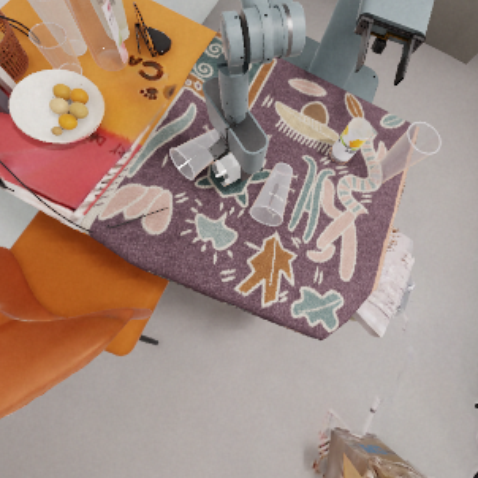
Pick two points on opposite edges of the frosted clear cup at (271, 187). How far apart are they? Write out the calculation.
Real span ≈ 14.9 cm
Edges: (264, 224), (277, 163)
Apparent span = sqrt((277 - 264)^2 + (224 - 163)^2) = 62 px
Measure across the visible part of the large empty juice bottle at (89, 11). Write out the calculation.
Real span ≈ 8.1 cm
Edges: (74, 19), (109, 3)
Apparent span = sqrt((109 - 74)^2 + (19 - 3)^2) = 38 px
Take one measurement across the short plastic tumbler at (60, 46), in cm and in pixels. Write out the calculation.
Real span ≈ 6.9 cm
Edges: (46, 59), (69, 40)
Apparent span = sqrt((69 - 46)^2 + (59 - 40)^2) = 30 px
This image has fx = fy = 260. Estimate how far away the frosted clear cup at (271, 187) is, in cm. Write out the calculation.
Distance = focal length * real span / apparent span = 260 * 14.9 / 62 = 62.5 cm
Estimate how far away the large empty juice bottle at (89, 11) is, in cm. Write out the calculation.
Distance = focal length * real span / apparent span = 260 * 8.1 / 38 = 55.4 cm
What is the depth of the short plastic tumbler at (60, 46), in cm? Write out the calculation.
Distance = focal length * real span / apparent span = 260 * 6.9 / 30 = 59.8 cm
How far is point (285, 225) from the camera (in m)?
0.63
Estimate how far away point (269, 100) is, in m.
0.71
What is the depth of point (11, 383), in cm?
39.7
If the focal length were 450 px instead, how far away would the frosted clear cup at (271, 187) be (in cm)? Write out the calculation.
Distance = focal length * real span / apparent span = 450 * 14.9 / 62 = 108.1 cm
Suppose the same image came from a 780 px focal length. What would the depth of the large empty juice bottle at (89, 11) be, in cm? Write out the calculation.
Distance = focal length * real span / apparent span = 780 * 8.1 / 38 = 166.3 cm
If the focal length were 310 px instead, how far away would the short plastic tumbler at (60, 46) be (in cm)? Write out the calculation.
Distance = focal length * real span / apparent span = 310 * 6.9 / 30 = 71.3 cm
